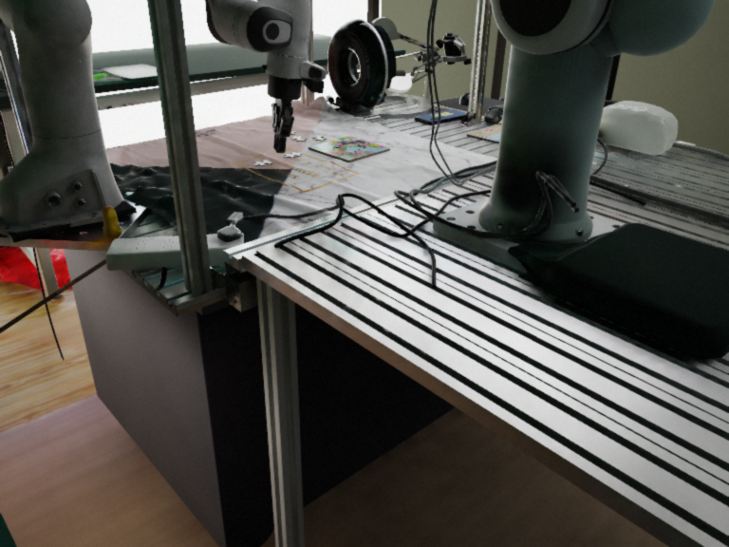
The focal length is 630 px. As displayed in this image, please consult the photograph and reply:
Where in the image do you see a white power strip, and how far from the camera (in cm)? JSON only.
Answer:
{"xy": [151, 257], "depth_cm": 98.5}

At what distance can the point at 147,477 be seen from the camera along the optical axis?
1601mm

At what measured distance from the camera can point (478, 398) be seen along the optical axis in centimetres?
62.1

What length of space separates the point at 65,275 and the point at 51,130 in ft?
5.264

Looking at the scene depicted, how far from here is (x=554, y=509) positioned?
1532 mm

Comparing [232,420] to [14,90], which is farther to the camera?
[14,90]

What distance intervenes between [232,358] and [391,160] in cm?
65.9

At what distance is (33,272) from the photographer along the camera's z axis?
2495mm

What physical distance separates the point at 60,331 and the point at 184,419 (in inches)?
46.92

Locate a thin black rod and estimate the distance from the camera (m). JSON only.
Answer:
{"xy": [600, 179], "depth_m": 1.171}

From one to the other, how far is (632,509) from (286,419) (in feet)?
1.972

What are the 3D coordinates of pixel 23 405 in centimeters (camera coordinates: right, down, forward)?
(-99.6, 38.7, 183.2)

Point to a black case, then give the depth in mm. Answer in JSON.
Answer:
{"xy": [647, 295], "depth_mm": 727}

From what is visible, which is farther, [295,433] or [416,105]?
[416,105]

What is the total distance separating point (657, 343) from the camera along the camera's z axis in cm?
71.2

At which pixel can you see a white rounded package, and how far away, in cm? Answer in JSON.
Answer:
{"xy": [644, 134], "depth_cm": 132.0}

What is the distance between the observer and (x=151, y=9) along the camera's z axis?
29.76 inches

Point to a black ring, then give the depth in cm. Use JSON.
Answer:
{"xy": [354, 42], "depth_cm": 179.2}

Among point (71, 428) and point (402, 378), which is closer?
point (402, 378)

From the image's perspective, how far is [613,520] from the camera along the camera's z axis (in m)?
1.505

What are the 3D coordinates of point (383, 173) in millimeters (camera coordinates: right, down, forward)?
(42, -227, 1421)

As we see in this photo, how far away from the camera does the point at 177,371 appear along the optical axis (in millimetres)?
1163

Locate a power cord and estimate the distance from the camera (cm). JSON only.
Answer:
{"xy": [298, 216], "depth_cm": 118.2}
